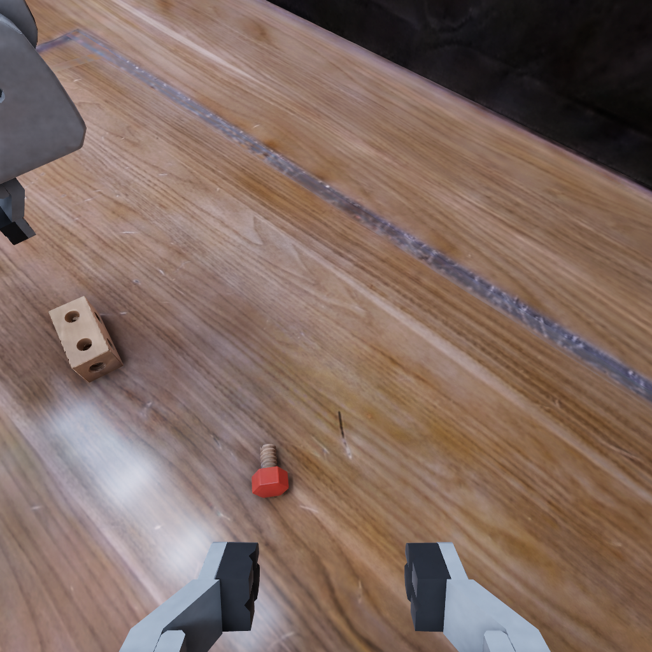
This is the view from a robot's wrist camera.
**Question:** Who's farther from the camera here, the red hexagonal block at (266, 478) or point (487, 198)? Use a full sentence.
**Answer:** Checking the red hexagonal block at (266, 478) against point (487, 198), the farther from the camera turns out to be point (487, 198).

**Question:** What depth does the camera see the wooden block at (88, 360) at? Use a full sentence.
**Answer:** The estimated depth of the wooden block at (88, 360) from the camera is 32.1 centimetres.

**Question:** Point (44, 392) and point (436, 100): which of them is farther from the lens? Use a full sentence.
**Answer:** Of point (44, 392) and point (436, 100), the camera is farther from point (436, 100).

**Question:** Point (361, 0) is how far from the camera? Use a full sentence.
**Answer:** The image puts point (361, 0) at a depth of 59.1 centimetres.

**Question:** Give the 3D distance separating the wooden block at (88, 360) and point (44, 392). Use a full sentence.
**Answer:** The estimated distance from point (44, 392) to the wooden block at (88, 360) is 5.5 centimetres.

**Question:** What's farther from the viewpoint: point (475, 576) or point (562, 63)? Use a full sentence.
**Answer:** Of the two, point (475, 576) and point (562, 63), the farther is point (562, 63).

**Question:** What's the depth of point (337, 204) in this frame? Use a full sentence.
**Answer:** The depth of point (337, 204) is 45.8 centimetres.

